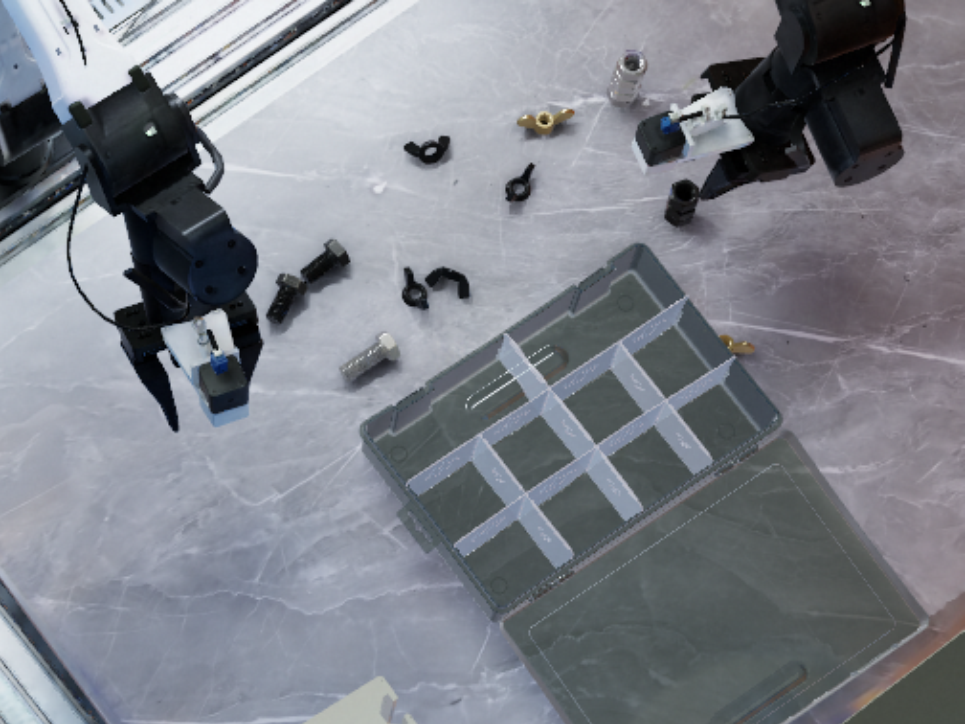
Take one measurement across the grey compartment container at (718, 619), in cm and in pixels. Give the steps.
Actual span ≈ 29.1 cm
Edge pixels: (501, 629), (780, 425)
Span in the image = √((780 − 501)² + (629 − 425)²) = 346 px
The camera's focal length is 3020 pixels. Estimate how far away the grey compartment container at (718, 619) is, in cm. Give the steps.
Depth = focal length × actual span ÷ span in the image = 3020 × 29.1 ÷ 346 = 254.0 cm
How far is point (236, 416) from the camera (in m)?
2.295
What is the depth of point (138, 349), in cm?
231.6
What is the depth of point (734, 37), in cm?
264.5
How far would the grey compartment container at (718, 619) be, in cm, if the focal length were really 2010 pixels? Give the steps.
Depth = focal length × actual span ÷ span in the image = 2010 × 29.1 ÷ 346 = 169.0 cm
